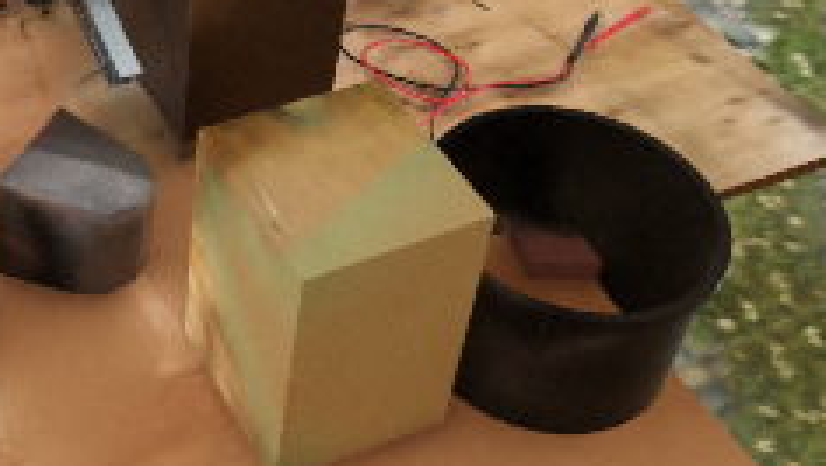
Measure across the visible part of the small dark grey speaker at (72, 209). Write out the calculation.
Real size ≈ 13.4 cm
Opposite edges: (62, 290), (83, 121)
Size in the image = √((83 − 62)² + (290 − 121)²) = 170 px
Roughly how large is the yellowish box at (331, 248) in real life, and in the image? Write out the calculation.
Real size ≈ 25.8 cm
Opposite edges: (278, 105), (402, 436)
Size in the image = √((402 − 278)² + (436 − 105)²) = 353 px
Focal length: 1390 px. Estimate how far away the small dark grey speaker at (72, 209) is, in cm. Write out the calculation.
Depth = focal length × real size ÷ size in the image = 1390 × 13.4 ÷ 170 = 109.6 cm
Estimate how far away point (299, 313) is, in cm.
86.3
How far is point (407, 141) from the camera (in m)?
0.95
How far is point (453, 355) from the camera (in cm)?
97.4
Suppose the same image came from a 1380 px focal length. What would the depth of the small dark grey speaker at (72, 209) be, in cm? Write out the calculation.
Depth = focal length × real size ÷ size in the image = 1380 × 13.4 ÷ 170 = 108.8 cm
